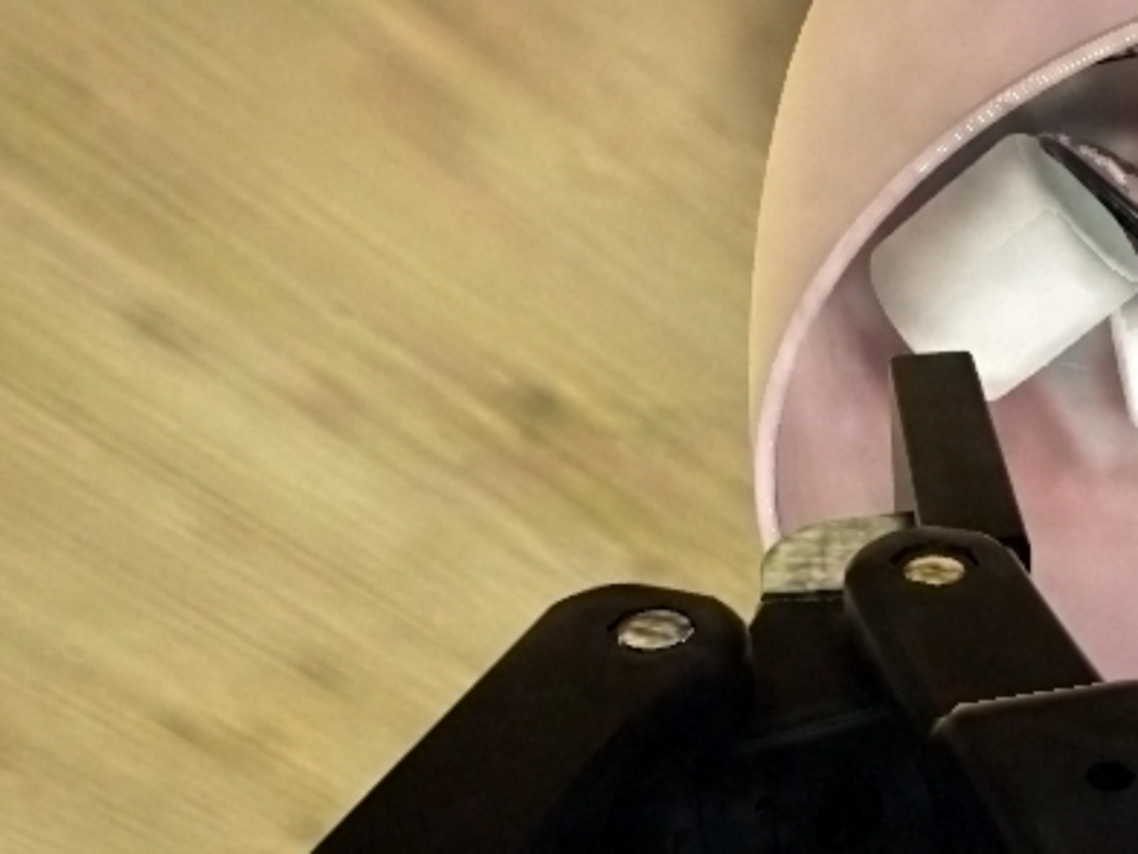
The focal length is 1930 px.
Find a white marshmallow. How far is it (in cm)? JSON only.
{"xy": [1011, 242], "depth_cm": 26.3}
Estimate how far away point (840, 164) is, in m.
0.201
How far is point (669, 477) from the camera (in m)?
0.334
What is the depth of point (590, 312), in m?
0.312
